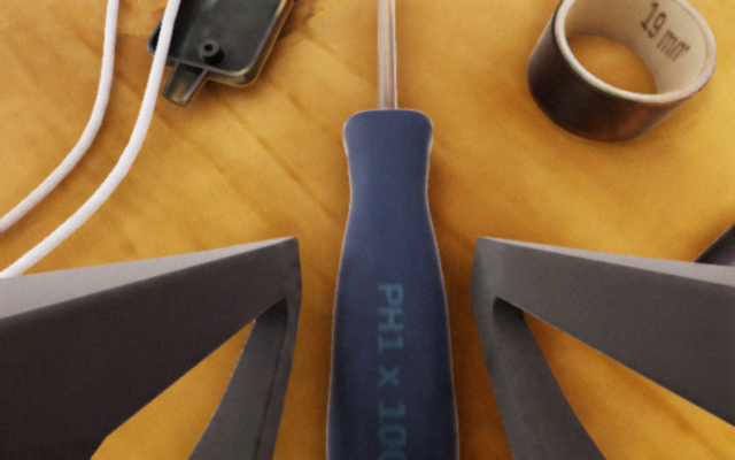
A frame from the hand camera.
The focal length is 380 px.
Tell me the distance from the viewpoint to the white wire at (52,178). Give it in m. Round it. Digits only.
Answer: 0.10
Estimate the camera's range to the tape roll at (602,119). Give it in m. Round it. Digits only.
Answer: 0.10
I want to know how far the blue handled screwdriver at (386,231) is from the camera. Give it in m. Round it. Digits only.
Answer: 0.08
